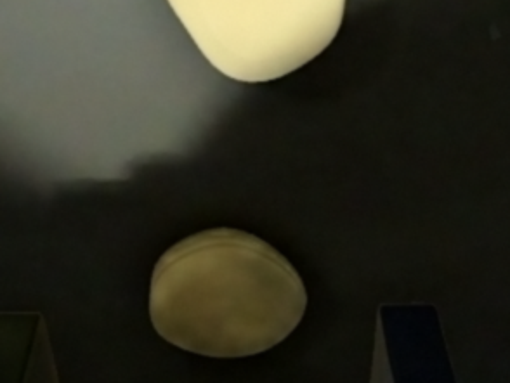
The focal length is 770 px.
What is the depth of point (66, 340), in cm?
13.2
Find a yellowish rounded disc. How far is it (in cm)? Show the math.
Location: (219, 274)
Edges: (151, 292), (304, 292)
Apparent size = 304 - 151 = 153 px
Physical size ~ 2.3 cm
Distance from the camera = focal length * physical size / apparent size = 770 * 2.3 / 153 = 11.6 cm
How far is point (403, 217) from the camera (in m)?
0.12
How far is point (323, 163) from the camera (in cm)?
11.1
